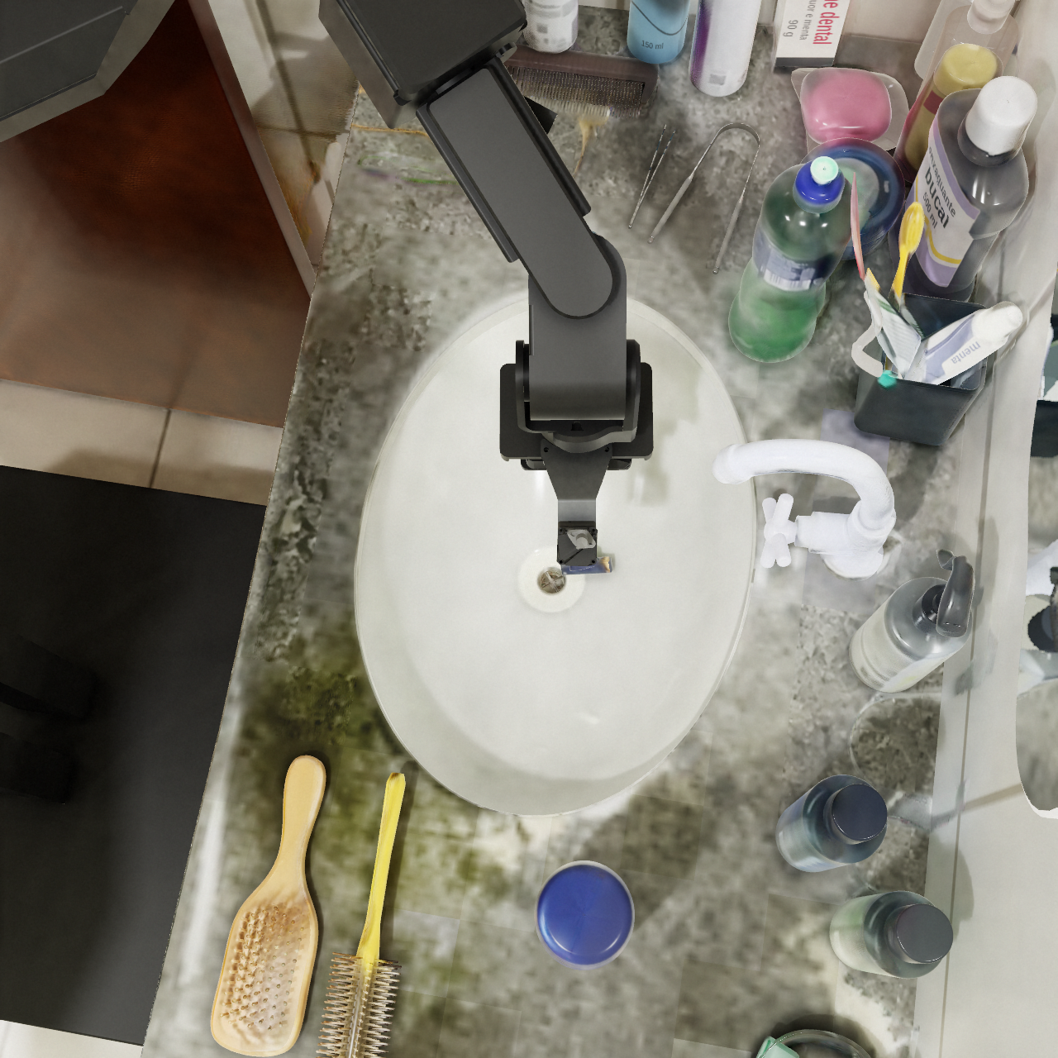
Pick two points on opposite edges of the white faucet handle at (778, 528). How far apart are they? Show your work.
True span: about 4.4 cm
Edge pixels: (777, 563), (779, 495)
Apparent span = sqrt((779 - 777)^2 + (563 - 495)^2) = 68 px
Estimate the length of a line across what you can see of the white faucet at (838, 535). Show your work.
True span: about 5.7 cm
Edge pixels: (796, 524), (882, 548)
Apparent span = sqrt((882 - 796)^2 + (548 - 524)^2) = 89 px
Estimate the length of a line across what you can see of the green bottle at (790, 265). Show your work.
True span: about 5.0 cm
Edge pixels: (752, 253), (828, 277)
Apparent span = sqrt((828 - 752)^2 + (277 - 253)^2) = 80 px
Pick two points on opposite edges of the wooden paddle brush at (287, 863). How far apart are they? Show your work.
True span: about 18.6 cm
Edge pixels: (249, 1055), (309, 755)
Apparent span = sqrt((309 - 249)^2 + (1055 - 755)^2) = 306 px
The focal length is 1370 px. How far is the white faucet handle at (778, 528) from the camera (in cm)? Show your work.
Distance from the camera = focal length * true span / apparent span = 1370 * 4.4 / 68 = 88.6 cm
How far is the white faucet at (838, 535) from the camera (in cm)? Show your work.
Distance from the camera = focal length * true span / apparent span = 1370 * 5.7 / 89 = 87.7 cm
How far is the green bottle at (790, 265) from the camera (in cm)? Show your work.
Distance from the camera = focal length * true span / apparent span = 1370 * 5.0 / 80 = 85.6 cm
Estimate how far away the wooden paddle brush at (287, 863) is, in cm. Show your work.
Distance from the camera = focal length * true span / apparent span = 1370 * 18.6 / 306 = 83.3 cm
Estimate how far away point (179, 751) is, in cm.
153.6
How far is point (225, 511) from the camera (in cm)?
161.6
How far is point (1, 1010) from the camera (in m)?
1.46
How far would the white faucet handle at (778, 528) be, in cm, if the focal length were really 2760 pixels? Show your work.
Distance from the camera = focal length * true span / apparent span = 2760 * 4.4 / 68 = 178.6 cm
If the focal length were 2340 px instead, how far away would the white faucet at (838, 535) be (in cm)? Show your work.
Distance from the camera = focal length * true span / apparent span = 2340 * 5.7 / 89 = 149.9 cm
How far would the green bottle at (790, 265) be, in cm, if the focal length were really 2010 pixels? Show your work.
Distance from the camera = focal length * true span / apparent span = 2010 * 5.0 / 80 = 125.6 cm
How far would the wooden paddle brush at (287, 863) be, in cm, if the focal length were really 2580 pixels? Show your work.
Distance from the camera = focal length * true span / apparent span = 2580 * 18.6 / 306 = 156.8 cm
